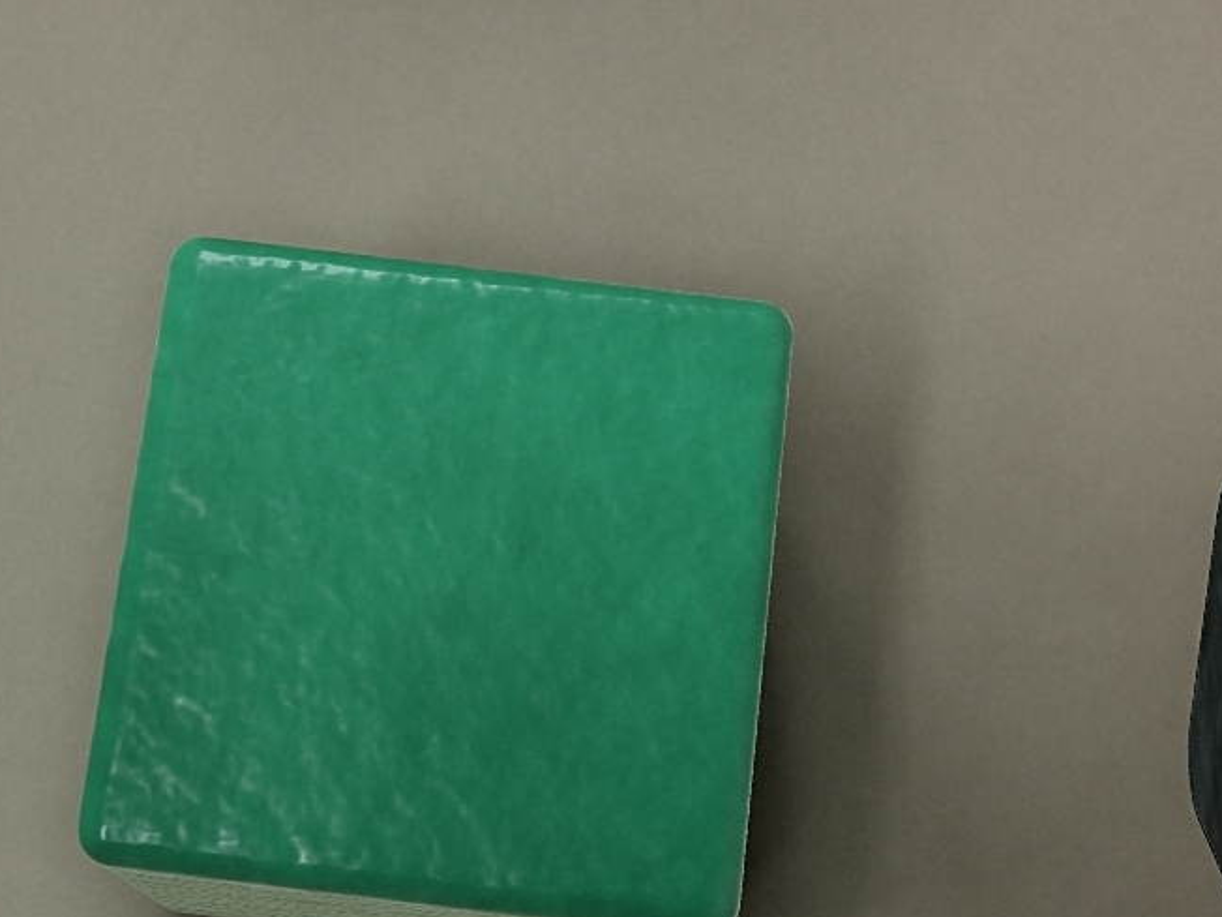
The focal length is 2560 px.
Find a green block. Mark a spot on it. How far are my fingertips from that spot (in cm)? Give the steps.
Where the fingertips would meet: pixel (470, 532), depth ~ 16.0 cm
Green block: pixel (327, 655), depth ~ 18.9 cm
Forward = object depth - fingertip depth = 18.9 - 16.0 = 2.9 cm
Right of the fingertips ~ -1.1 cm
Down from the fingertips ~ 1.0 cm
Distance = sqrt(forward**2 + right**2 + down**2) = sqrt(2.9**2 + (-1.1)**2 + 1.0**2) = 3.3 cm
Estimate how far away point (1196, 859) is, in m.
0.235
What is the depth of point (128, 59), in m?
0.255
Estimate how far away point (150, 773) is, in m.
0.187
